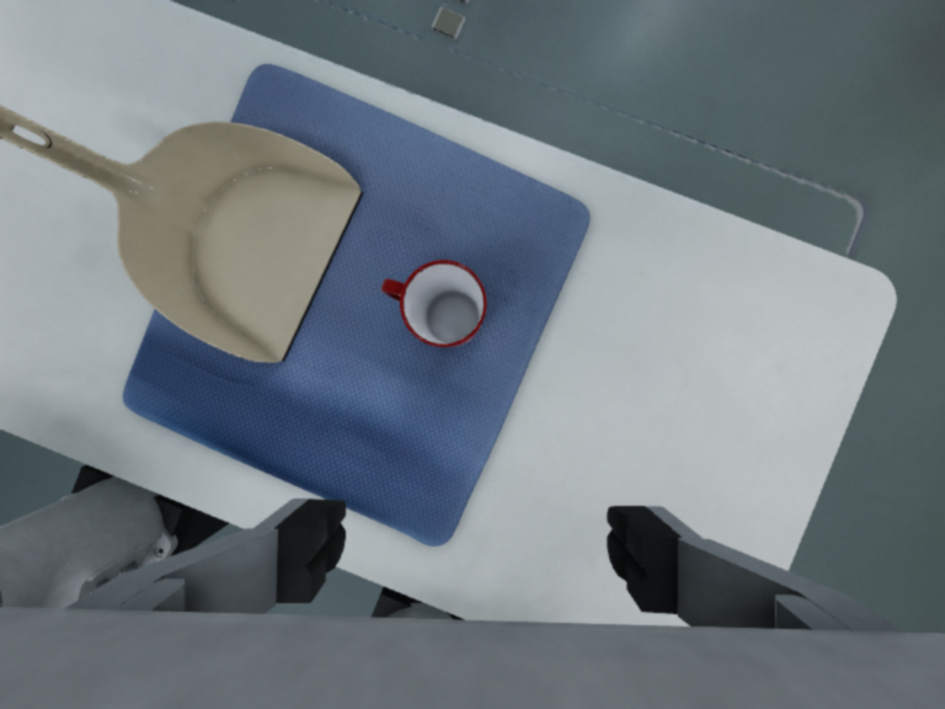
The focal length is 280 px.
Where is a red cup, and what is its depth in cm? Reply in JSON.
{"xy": [457, 293], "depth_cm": 30.9}
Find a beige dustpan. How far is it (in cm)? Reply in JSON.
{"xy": [211, 245], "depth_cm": 31.6}
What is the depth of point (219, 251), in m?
0.316
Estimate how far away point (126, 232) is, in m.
0.265
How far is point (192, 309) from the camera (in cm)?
30.1
